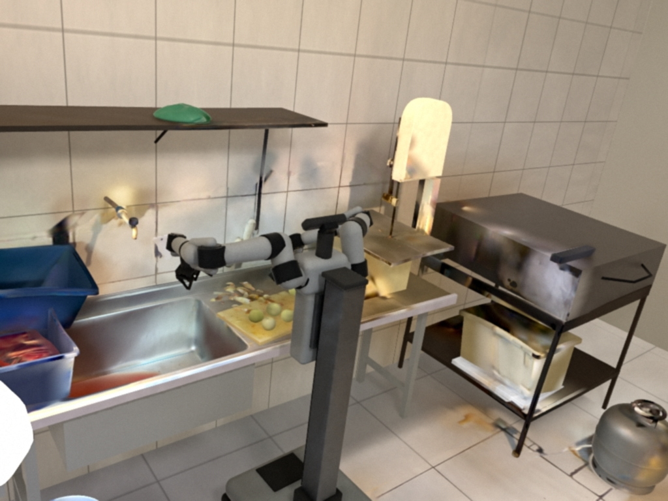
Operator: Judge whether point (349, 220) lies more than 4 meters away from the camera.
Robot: nope
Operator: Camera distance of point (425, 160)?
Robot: Looking through the camera, point (425, 160) is about 2.5 meters away.
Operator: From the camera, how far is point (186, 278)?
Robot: As far as I can tell, point (186, 278) is 2.1 meters from the camera.
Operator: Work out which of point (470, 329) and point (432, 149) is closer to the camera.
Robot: Of point (432, 149) and point (470, 329), the one nearer the lens is point (432, 149).
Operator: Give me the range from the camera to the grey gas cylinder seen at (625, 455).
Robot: The depth of the grey gas cylinder seen at (625, 455) is 2.8 meters.
